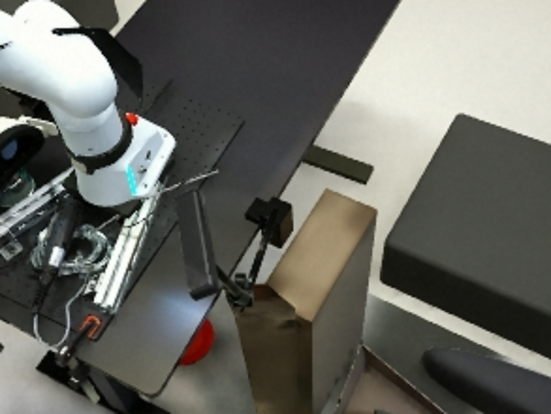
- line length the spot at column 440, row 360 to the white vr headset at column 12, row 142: 1.2 metres.
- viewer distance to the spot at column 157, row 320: 1.3 metres.
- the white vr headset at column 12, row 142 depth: 1.5 metres.
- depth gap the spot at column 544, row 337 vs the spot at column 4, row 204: 0.4 metres.
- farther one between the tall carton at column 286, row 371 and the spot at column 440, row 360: The spot at column 440, row 360.
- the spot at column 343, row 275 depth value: 1.5 metres.
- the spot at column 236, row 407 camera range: 2.0 metres.
